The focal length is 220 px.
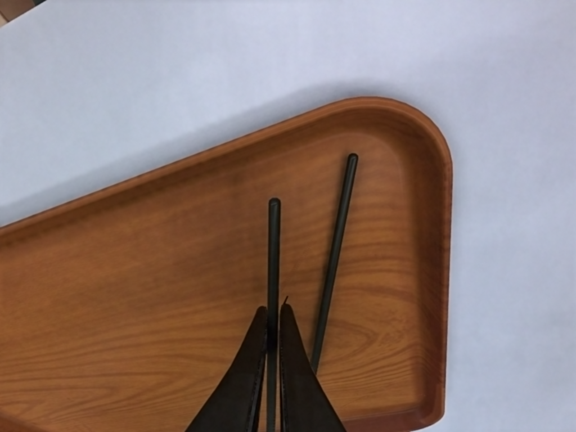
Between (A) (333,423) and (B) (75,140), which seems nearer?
(A) (333,423)

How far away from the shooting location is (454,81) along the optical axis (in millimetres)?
71

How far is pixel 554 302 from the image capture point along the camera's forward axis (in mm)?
124

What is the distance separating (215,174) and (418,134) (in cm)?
7.0

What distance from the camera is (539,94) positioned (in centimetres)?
7.2

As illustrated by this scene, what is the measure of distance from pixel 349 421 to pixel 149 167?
0.841 feet

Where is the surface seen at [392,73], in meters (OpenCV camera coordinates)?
(0.034, -0.046, 0.070)

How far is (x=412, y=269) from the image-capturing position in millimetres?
107

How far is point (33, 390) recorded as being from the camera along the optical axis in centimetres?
17.2

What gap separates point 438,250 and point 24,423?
37.7 cm

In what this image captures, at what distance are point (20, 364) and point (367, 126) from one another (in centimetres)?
26.7

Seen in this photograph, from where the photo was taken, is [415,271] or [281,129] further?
[415,271]

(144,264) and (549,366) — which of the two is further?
(549,366)

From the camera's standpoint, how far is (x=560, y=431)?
0.220 m

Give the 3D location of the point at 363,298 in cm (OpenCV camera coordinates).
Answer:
(4.1, 4.5, 11.8)

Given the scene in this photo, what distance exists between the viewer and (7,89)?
2.84 inches

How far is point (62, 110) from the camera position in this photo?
75 mm
